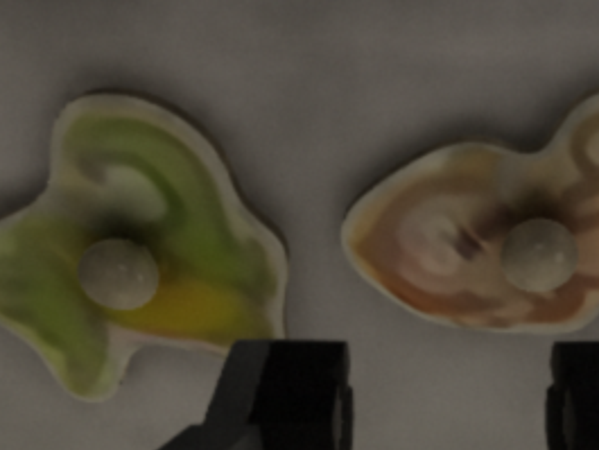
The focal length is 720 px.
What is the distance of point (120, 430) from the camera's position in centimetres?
16.9

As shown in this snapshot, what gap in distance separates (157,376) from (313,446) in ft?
0.272

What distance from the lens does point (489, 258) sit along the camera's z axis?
0.416 feet

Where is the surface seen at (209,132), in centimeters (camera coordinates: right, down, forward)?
(-1.4, -1.5, 12.7)

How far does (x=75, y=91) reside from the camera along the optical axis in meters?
0.128

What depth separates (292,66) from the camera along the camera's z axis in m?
0.120

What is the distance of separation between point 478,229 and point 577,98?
28mm

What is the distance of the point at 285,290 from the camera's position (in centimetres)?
13.9

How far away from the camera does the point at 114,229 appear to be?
0.137 m

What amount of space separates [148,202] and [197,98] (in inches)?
0.81

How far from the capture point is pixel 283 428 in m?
0.081

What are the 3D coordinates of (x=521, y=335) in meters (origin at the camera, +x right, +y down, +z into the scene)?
(0.044, 0.022, 0.139)

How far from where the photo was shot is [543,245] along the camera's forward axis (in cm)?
11.3

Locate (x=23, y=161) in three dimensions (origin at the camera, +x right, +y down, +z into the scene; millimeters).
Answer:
(-46, -11, 137)

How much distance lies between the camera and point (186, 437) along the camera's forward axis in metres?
0.080

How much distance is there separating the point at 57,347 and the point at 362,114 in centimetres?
7.9
